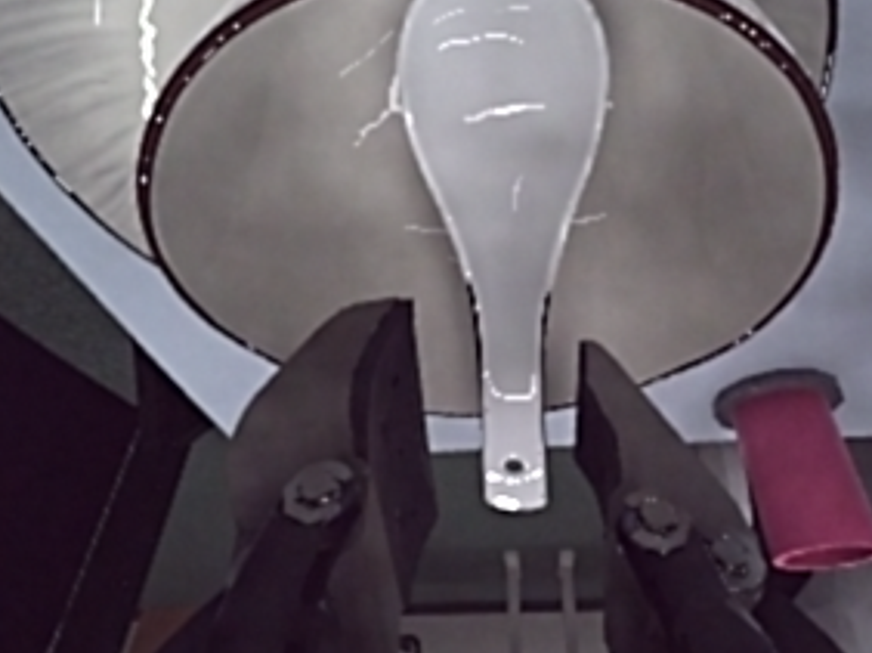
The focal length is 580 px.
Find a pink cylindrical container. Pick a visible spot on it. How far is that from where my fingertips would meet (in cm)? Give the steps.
Where the fingertips would meet: at (504, 351), depth ≈ 12.8 cm
Pink cylindrical container: at (790, 422), depth ≈ 27.2 cm
Forward = object depth − fingertip depth = 27.2 − 12.8 = 14.4 cm
Right of the fingertips ≈ 13.5 cm
Down from the fingertips ≈ 5.9 cm
Straight-line distance = √(forward² + right² + down²) = √(14.4² + 13.5² + 5.9²) = 20.6 cm
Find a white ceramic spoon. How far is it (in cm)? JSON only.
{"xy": [524, 78], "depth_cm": 12.7}
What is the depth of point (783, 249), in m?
0.11
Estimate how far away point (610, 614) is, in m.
0.09
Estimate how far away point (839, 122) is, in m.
0.17
